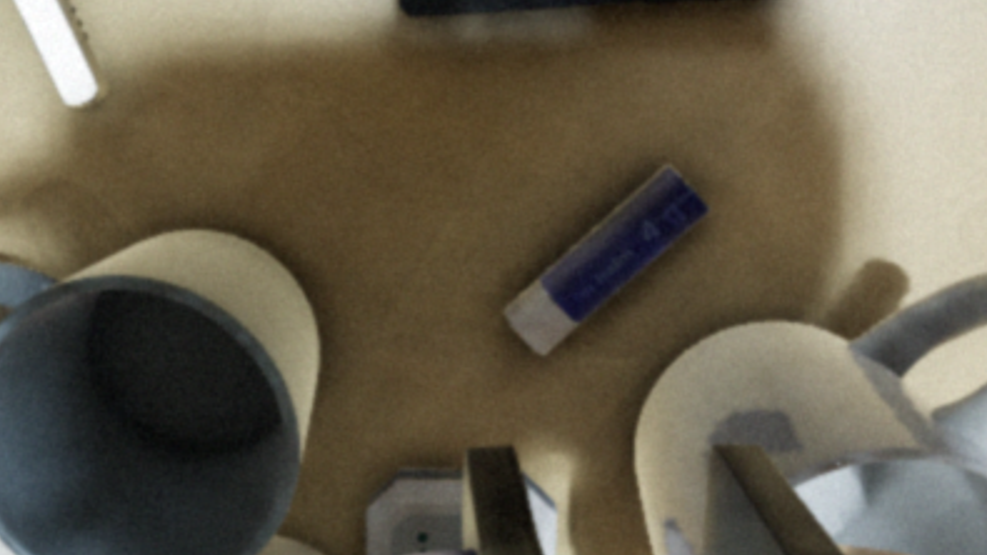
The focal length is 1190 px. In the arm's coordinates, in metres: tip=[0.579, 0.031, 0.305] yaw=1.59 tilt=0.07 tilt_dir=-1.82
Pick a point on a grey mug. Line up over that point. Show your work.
Grey mug: at (101, 416)
Where the gripper would land: (526, 222)
Error right in the picture ≈ -0.134 m
Error up in the picture ≈ -0.059 m
Picture right, in the arm's axes = (cos(yaw), sin(yaw)) = (cos(1.59), sin(1.59)) = (-0.019, 1.000)
Picture up, in the arm's axes = (-sin(yaw), cos(yaw)) = (-1.000, -0.019)
Move = error right · picture right + error up · picture up = -0.134 · (-0.019, 1.000) + (-0.059) · (-1.000, -0.019) = (0.062, -0.133) m
Goal = tip + move = (0.579, 0.031) + (0.062, -0.133) = (0.641, -0.102) m
Length of the move = √(0.062² + (-0.133)²) = 0.147 m
Lined up before the move (within 0.02 m)? 0.147 ≥ 0.02, so no
